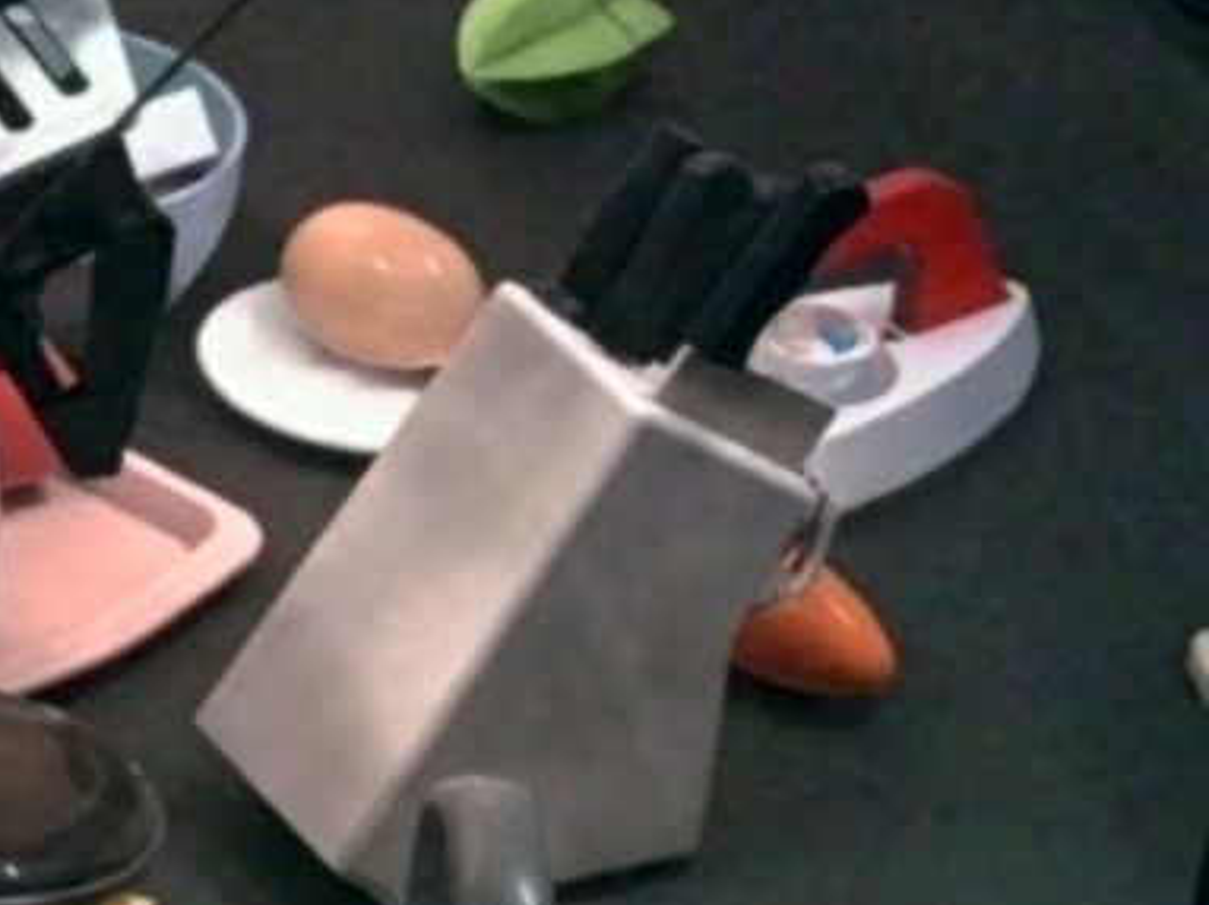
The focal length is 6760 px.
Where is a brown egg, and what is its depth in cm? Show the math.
Position in the image: (337, 289)
Edges: (333, 350), (420, 220)
Size in pixels = √((420 - 333)² + (350 - 220)²) = 156 px
Real size ≈ 4.3 cm
Distance from the camera = focal length × real size / size in pixels = 6760 × 4.3 / 156 = 186.3 cm
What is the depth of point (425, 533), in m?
1.628
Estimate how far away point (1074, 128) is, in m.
2.050
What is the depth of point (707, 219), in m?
1.618
